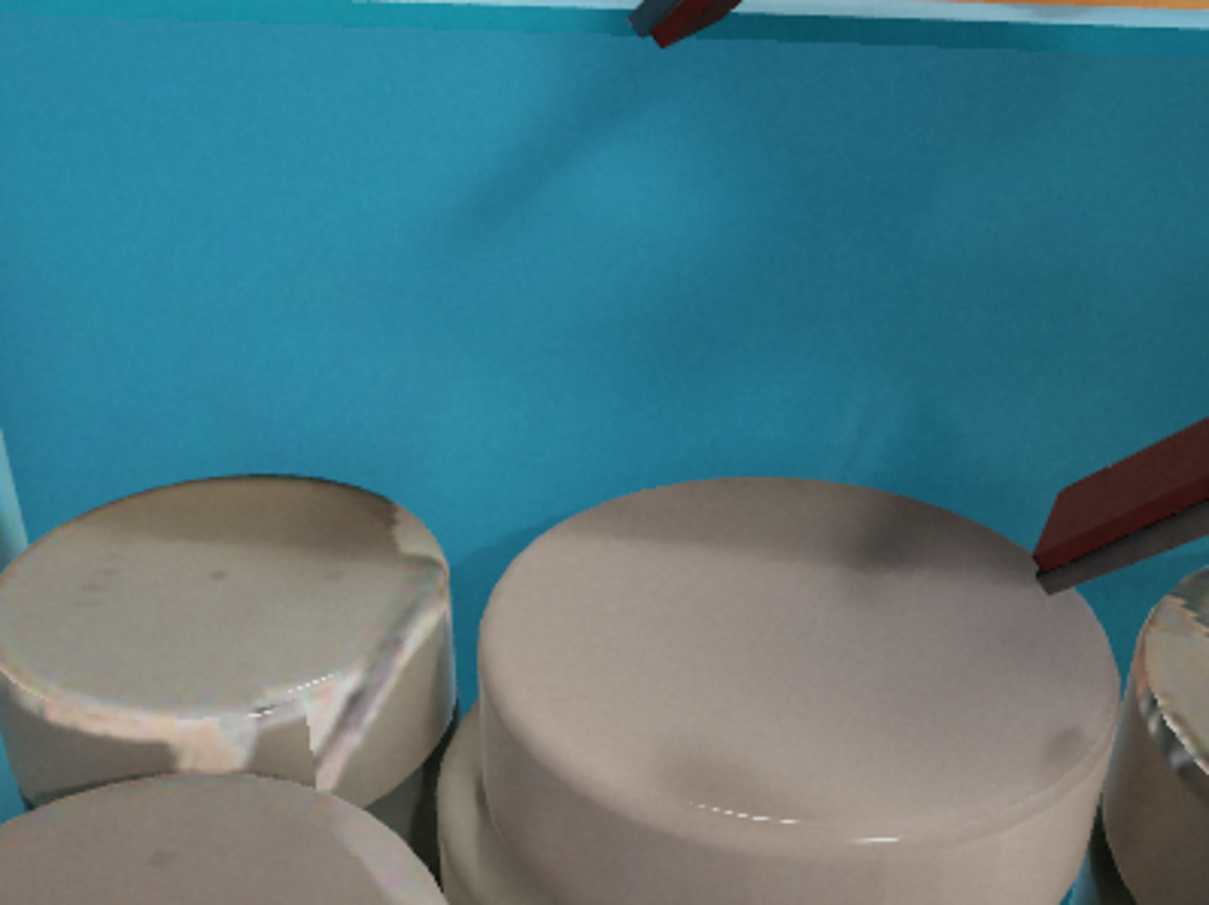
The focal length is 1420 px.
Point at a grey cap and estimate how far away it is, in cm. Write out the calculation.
Position in the image: (812, 663)
Edge pixels: (480, 734), (1114, 734)
Size in the image = 1114 − 480 = 634 px
Physical size ≈ 10.6 cm
Depth = focal length × physical size / size in the image = 1420 × 10.6 / 634 = 23.7 cm
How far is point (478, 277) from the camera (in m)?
0.310
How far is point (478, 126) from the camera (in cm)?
29.3
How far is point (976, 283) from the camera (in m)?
0.287
